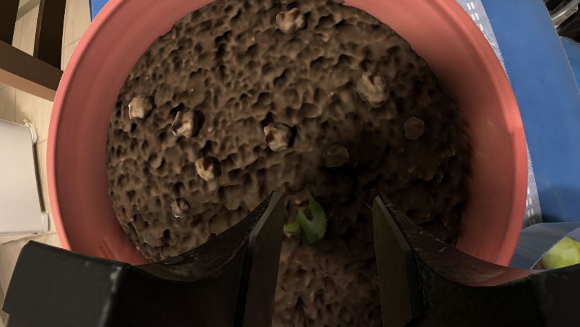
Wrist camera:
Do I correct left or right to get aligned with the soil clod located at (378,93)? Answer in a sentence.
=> Relative to my fingers, the soil clod located at (378,93) is on my right.
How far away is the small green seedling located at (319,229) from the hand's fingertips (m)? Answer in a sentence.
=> The Euclidean distance from the gripper fingertips to the small green seedling located at (319,229) is 0.076 metres.
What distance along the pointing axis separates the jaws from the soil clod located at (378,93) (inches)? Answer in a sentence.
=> The remaining forward travel before the fingers are even with the soil clod located at (378,93) is 3.2 inches.
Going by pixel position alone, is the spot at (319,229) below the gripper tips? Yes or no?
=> Yes.
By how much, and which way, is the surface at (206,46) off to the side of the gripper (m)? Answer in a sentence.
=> I need to move sideways to line up with the surface at (206,46), and the move is 0.088 metres left.
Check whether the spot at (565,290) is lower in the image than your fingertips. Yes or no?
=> Yes.
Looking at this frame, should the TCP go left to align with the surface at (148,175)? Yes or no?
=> yes
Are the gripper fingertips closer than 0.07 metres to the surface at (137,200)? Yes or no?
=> no
